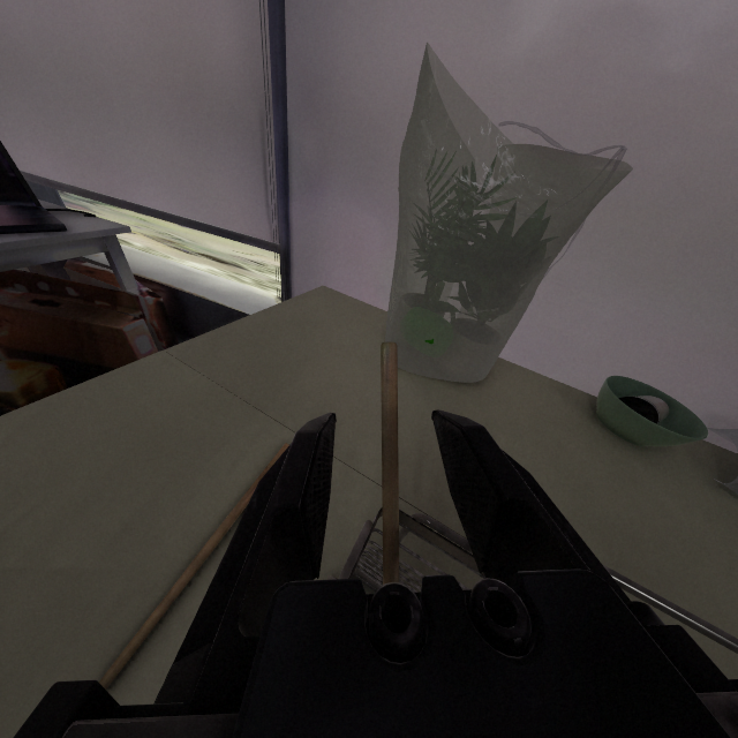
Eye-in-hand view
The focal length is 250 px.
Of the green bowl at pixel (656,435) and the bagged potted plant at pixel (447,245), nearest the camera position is the bagged potted plant.
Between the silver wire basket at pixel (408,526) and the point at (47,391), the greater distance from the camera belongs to the point at (47,391).
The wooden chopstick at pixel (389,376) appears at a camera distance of 11 cm.
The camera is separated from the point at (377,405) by 37 cm.
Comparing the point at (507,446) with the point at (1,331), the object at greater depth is the point at (1,331).
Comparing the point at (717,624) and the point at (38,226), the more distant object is the point at (38,226).
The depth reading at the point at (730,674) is 21 cm.
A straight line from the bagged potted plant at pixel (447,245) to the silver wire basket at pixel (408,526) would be 27 cm long.
